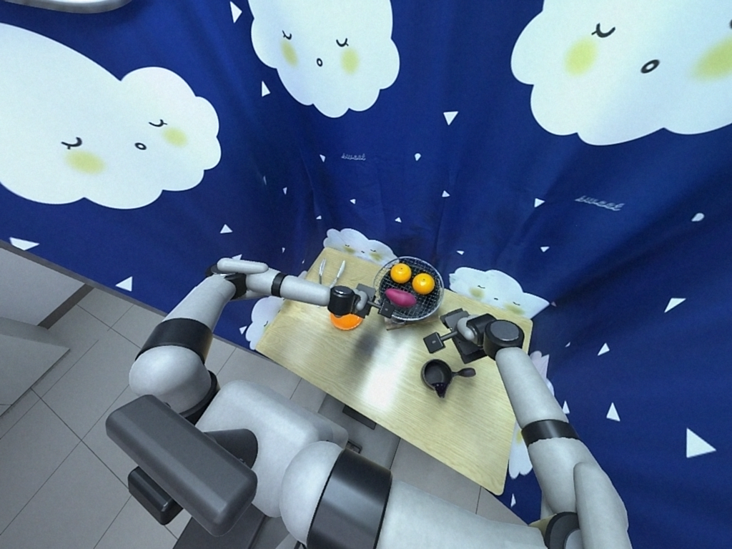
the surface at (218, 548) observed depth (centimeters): 34.3
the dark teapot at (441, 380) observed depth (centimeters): 85.9
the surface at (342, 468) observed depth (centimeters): 24.3
